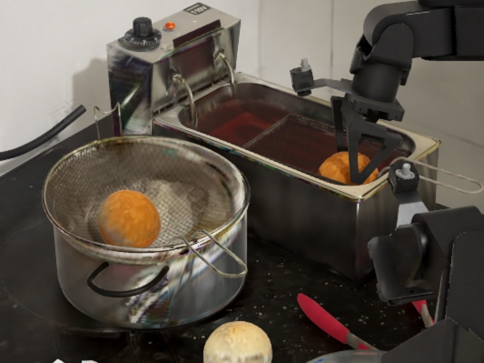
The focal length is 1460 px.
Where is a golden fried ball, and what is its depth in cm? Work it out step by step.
Location: (132, 210)
Opposite edges: (97, 218), (160, 218)
Span in the image = 160 − 97 = 63 px
Physical span ≈ 7.6 cm
Depth = focal length × physical span ÷ span in the image = 1460 × 7.6 ÷ 63 = 176.1 cm
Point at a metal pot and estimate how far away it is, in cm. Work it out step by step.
Location: (86, 287)
Opposite edges: (57, 270), (228, 303)
Span in the image = √((228 − 57)² + (303 − 270)²) = 174 px
Physical span ≈ 21.1 cm
Depth = focal length × physical span ÷ span in the image = 1460 × 21.1 ÷ 174 = 177.0 cm
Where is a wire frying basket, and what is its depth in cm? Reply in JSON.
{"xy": [399, 148], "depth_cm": 184.6}
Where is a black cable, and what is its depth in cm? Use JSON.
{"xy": [11, 153], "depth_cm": 195.9}
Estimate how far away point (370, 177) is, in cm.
179.5
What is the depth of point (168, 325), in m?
1.714
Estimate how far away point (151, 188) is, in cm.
185.4
